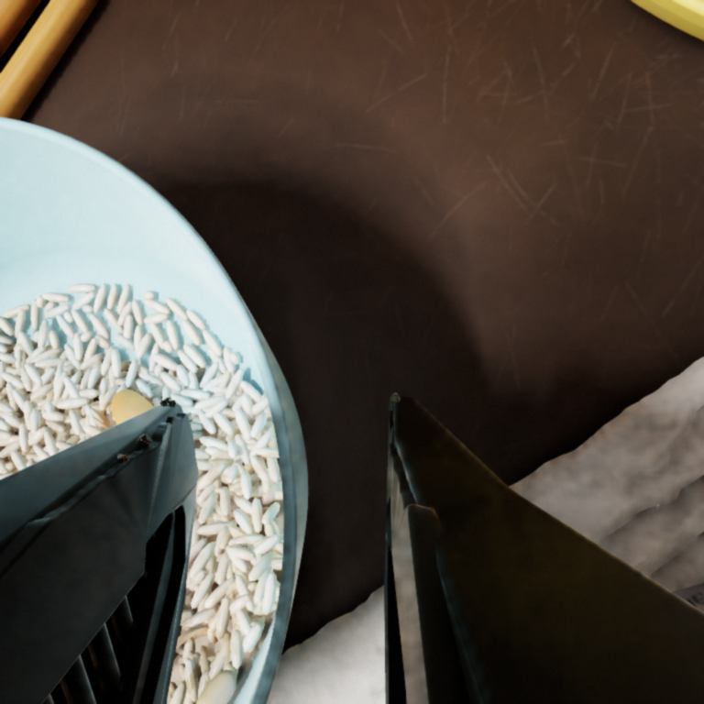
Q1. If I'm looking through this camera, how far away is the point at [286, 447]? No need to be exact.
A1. That's 8 cm.

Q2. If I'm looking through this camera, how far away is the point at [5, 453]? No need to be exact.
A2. That's 13 cm.

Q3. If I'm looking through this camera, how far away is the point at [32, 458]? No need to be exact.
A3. That's 13 cm.

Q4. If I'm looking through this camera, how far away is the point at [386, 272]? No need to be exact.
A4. That's 13 cm.

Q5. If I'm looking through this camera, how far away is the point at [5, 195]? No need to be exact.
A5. That's 12 cm.

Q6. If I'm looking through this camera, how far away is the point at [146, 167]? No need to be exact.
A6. That's 14 cm.

